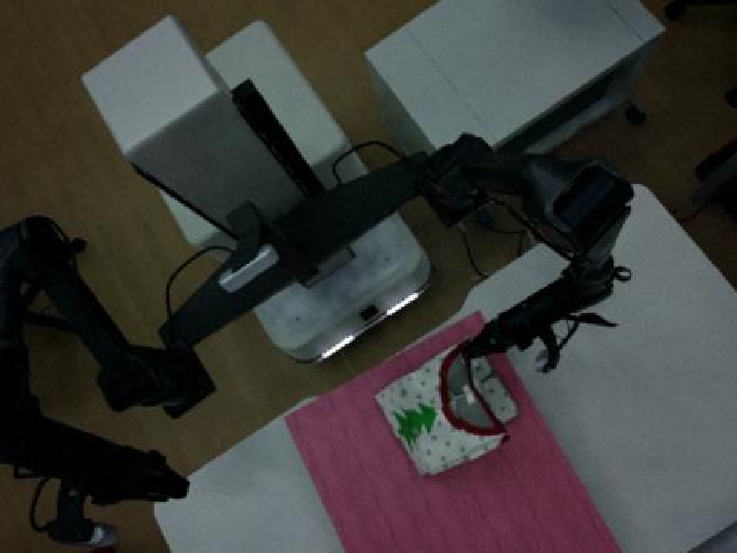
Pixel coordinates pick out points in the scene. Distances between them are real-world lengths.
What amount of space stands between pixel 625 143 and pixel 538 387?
1170 mm

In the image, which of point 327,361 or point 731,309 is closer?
point 731,309

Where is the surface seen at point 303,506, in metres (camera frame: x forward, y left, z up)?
(1.157, 0.129, -0.454)

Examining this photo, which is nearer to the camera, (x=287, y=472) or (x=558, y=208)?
(x=558, y=208)

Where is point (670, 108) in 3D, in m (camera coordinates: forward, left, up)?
(1.949, -0.993, 0.554)

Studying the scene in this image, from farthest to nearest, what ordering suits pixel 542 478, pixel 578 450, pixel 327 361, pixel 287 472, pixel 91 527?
pixel 327 361 → pixel 287 472 → pixel 578 450 → pixel 542 478 → pixel 91 527

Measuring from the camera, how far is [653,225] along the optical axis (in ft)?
3.80

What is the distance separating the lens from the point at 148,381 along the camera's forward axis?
89.8cm

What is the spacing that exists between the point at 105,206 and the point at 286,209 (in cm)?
140.5

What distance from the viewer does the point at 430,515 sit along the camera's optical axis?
3.421ft

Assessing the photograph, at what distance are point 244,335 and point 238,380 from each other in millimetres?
153

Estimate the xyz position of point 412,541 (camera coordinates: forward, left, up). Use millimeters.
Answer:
(1039, -77, -469)

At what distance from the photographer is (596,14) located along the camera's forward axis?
5.240 feet

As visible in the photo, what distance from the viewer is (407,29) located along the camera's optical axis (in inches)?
66.25

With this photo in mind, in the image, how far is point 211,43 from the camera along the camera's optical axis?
2.29 metres

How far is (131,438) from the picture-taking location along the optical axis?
2.02 m

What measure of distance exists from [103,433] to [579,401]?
165.2 centimetres

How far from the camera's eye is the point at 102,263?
217.9 centimetres

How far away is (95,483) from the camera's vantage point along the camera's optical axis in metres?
0.67

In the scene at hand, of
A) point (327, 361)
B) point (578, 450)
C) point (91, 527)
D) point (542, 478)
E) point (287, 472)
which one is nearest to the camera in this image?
point (91, 527)

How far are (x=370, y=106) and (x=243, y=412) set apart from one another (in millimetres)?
1169

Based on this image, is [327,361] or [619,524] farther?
[327,361]

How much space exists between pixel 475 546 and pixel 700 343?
558 millimetres
